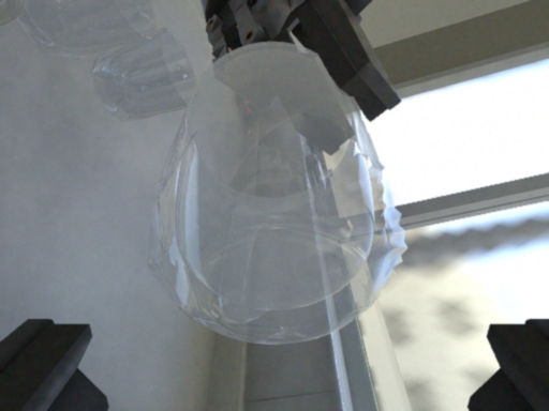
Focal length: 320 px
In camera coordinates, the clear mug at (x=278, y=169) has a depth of 64 millimetres.
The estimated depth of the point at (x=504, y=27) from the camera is 1498 millimetres.
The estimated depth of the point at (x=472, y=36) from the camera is 1521 millimetres.
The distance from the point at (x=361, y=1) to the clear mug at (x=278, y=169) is 114 millimetres.
